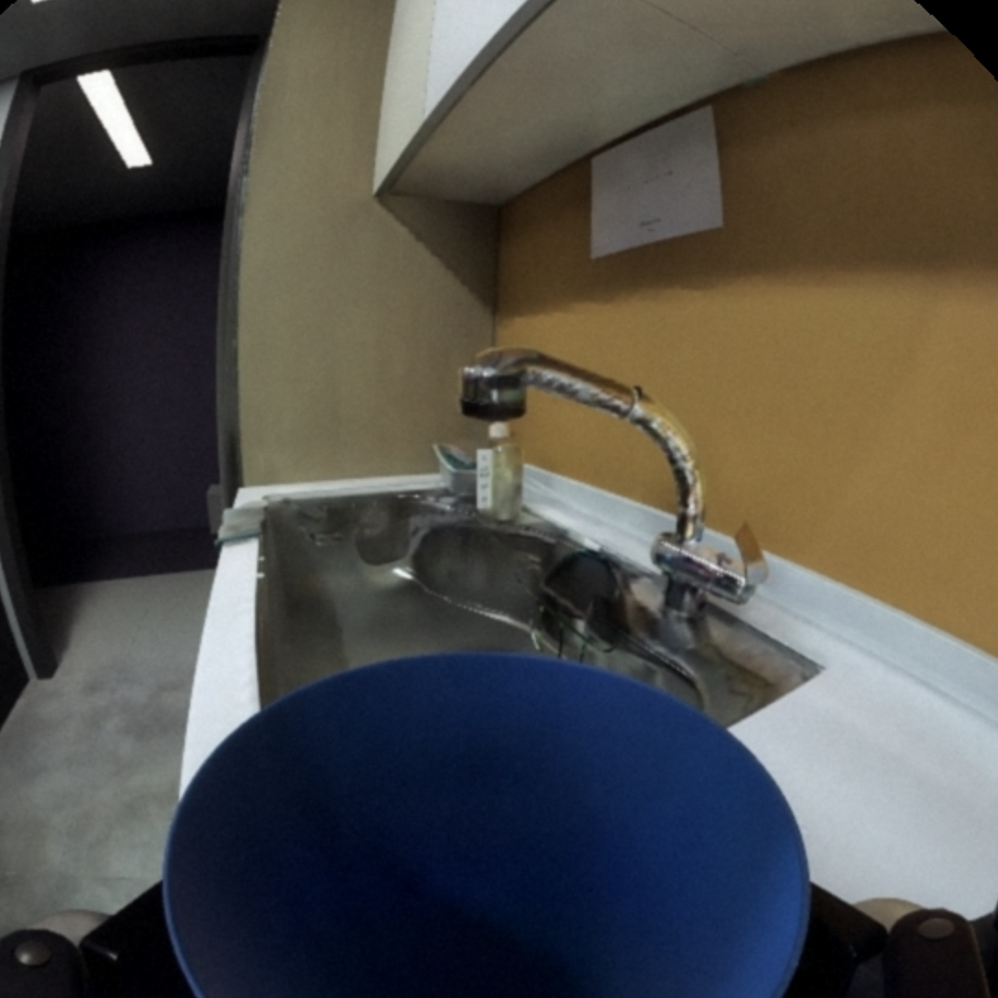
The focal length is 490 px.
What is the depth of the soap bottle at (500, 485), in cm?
84.1
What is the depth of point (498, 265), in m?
1.06
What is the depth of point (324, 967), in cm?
8.0
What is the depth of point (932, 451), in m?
0.31
